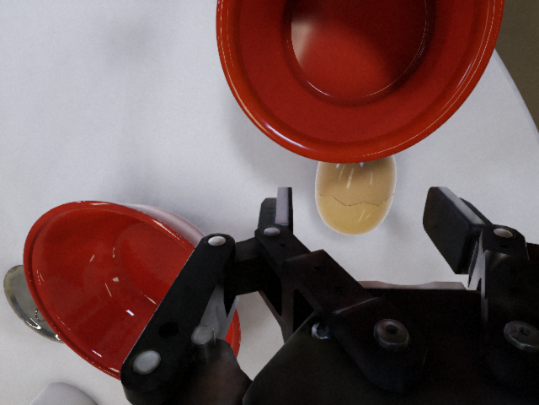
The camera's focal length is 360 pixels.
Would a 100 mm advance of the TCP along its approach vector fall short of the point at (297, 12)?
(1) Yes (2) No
(2) No
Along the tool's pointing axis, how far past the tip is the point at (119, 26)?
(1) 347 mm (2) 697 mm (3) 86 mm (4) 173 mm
(3) 86 mm
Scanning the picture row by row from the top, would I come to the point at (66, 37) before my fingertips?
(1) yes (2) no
(1) yes
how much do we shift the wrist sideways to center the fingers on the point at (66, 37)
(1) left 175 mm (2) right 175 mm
(1) left 175 mm
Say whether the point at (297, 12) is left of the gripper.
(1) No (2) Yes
(2) Yes
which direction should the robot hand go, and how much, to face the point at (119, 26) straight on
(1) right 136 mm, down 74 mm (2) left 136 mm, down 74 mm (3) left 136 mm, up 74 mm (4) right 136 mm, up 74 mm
(3) left 136 mm, up 74 mm
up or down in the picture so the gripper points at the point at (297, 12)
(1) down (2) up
(2) up
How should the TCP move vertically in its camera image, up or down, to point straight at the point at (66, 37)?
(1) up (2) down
(1) up
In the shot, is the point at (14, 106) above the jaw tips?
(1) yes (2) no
(1) yes
